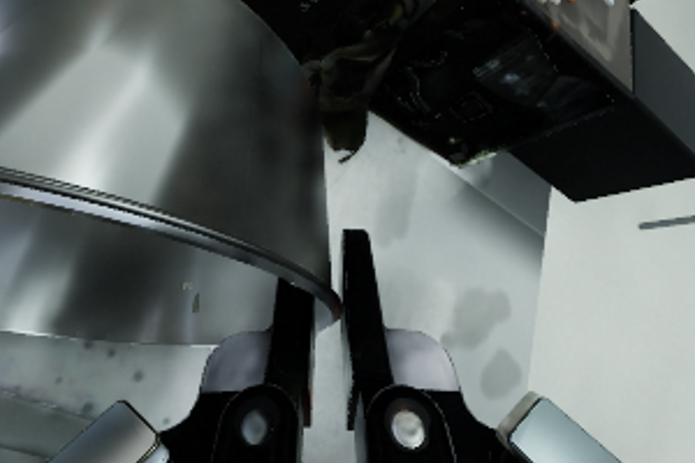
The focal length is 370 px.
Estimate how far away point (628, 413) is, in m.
1.151
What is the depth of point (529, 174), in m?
1.231
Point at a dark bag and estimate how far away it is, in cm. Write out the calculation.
Pixel: (344, 65)
Endpoints: (310, 49), (382, 77)
Size in the image = sqrt((382 - 310)^2 + (77 - 49)^2) = 77 px
True size ≈ 15.9 cm
Depth = focal length * true size / size in the image = 370 * 15.9 / 77 = 76.4 cm
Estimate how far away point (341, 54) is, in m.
0.725
